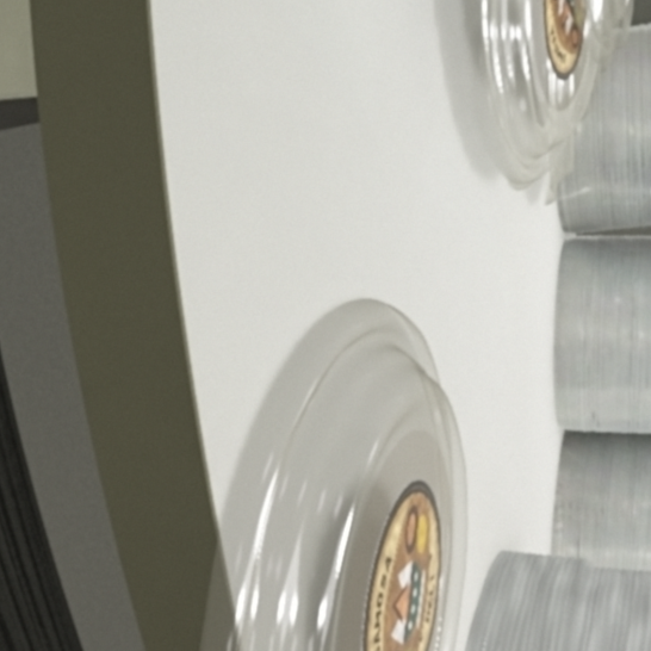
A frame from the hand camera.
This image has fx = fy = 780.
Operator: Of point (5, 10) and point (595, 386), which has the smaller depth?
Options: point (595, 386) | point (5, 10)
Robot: point (5, 10)
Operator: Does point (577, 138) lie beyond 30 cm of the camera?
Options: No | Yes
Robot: Yes
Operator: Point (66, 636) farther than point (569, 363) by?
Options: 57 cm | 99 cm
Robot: 57 cm
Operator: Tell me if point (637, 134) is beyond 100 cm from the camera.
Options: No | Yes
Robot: No
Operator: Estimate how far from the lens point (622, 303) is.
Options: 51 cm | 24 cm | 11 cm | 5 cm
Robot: 51 cm
